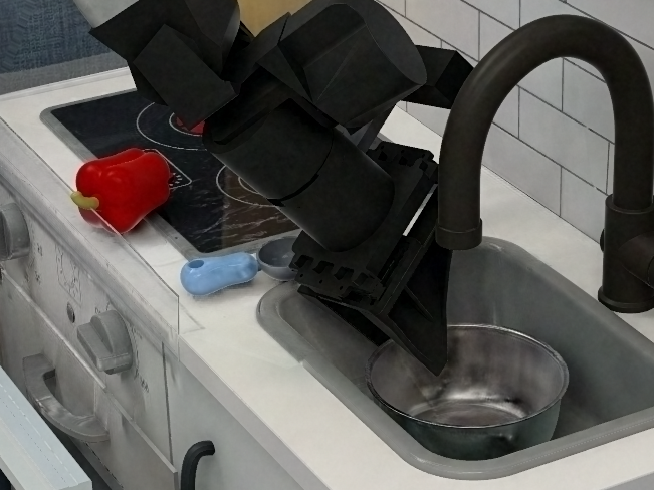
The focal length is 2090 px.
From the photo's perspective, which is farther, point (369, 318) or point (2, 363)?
point (2, 363)

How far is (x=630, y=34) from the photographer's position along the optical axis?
1.24 metres

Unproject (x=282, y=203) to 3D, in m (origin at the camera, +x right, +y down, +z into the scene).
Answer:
(-0.025, -0.024, 1.186)

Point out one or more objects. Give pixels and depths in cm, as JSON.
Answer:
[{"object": "oven knob", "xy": [8, 245], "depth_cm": 148.9}, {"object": "red capsicum", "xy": [131, 172], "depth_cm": 133.5}]

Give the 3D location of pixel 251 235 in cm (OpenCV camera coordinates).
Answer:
(-4.8, -0.6, 133.9)

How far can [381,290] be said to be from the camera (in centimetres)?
118.7

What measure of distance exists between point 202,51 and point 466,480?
26.8 cm

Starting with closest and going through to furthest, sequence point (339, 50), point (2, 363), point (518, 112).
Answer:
point (339, 50) → point (518, 112) → point (2, 363)

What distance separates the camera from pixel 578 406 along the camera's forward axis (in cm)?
126.7

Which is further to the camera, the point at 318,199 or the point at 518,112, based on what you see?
the point at 518,112

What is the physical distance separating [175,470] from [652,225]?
0.34 m

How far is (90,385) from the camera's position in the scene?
4.692ft

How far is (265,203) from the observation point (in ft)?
4.53

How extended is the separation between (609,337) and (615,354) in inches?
0.42

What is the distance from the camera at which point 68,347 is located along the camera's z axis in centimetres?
145.5

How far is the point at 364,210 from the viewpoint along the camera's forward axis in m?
1.19

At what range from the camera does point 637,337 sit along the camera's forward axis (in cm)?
120.6

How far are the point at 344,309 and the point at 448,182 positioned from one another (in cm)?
13.9
